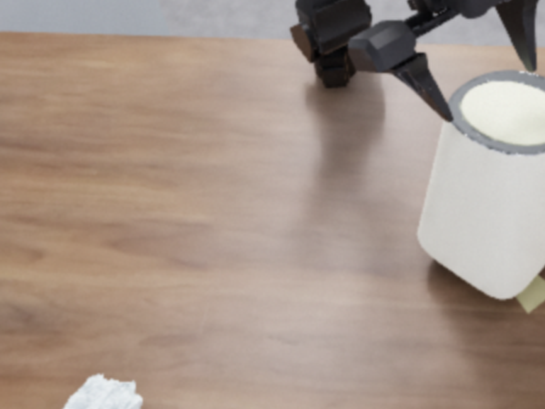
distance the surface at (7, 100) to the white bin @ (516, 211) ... 28.3 inches
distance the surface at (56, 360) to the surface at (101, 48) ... 18.3 inches
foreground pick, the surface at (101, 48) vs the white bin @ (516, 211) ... the white bin @ (516, 211)
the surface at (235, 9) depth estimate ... 94.2 inches
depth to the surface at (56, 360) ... 39.8 inches
